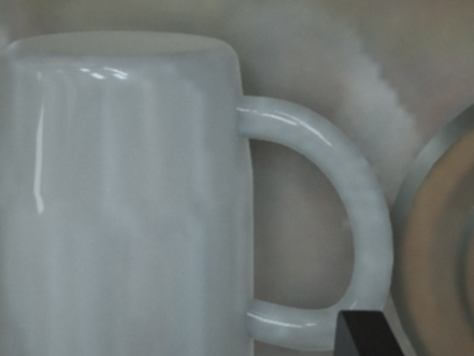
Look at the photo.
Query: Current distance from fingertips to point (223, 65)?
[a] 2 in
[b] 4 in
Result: [a] 2 in
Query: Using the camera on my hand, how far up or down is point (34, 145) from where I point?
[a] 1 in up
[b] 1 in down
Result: [a] 1 in up
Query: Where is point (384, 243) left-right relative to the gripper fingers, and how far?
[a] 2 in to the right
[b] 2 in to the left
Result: [a] 2 in to the right
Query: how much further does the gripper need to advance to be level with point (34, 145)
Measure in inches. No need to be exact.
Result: 1 in
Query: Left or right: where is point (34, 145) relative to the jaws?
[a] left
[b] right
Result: [a] left
